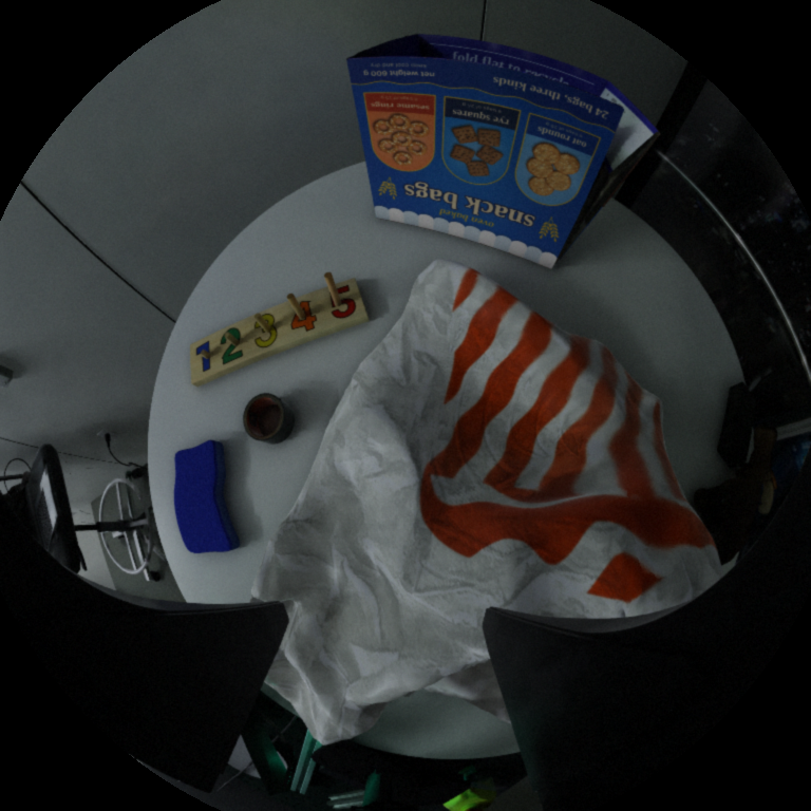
<question>Compute the lateral displacement of the blue block seen at (206, 513) from the center of the fingertips. (Unit: mm) Use a full sentence.</question>
<answer>Laterally, the blue block seen at (206, 513) lies away from the gripper tips by 192 mm left.</answer>
<question>600 mm forward along the gripper axis — would that still leave it short of the wooden peg toy seen at (283, 329)? (yes/no)</question>
<answer>no</answer>
<question>Sideways adjustment for the wooden peg toy seen at (283, 329)? (Unit: mm) Use a full sentence.</question>
<answer>The sideways correction needed to align the end effector with the wooden peg toy seen at (283, 329) is 122 mm left.</answer>
<question>Tell me the sideways distance I'd have to cover to line up with the point at (562, 130). (Unit: mm) Use a full sentence.</question>
<answer>The lateral offset of the point at (562, 130) from the gripper fingertips is 145 mm right.</answer>
